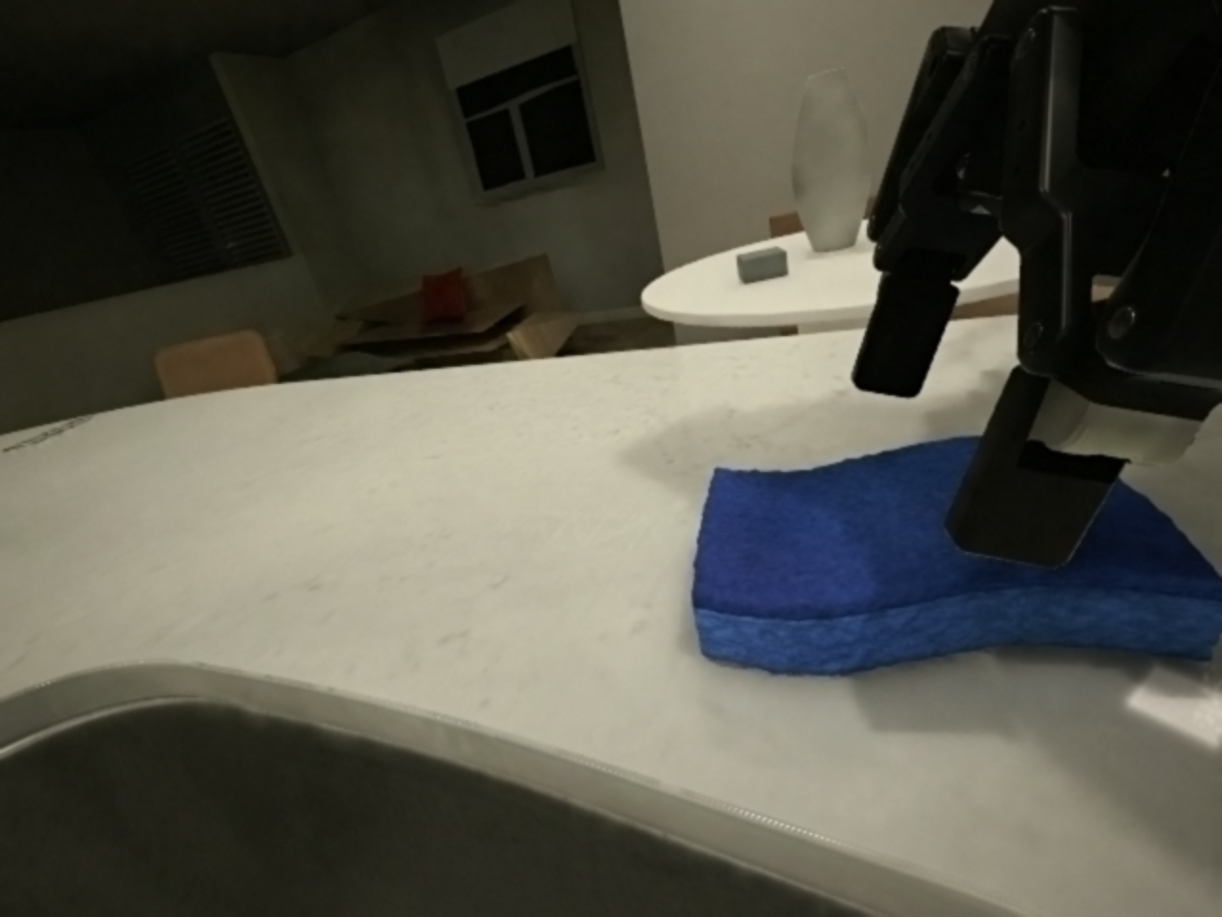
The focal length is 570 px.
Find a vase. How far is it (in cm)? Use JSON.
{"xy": [833, 96], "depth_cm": 141.4}
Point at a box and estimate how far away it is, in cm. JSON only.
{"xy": [764, 258], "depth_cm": 140.5}
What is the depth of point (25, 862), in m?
0.223
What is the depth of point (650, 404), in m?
0.346
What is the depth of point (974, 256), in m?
0.167
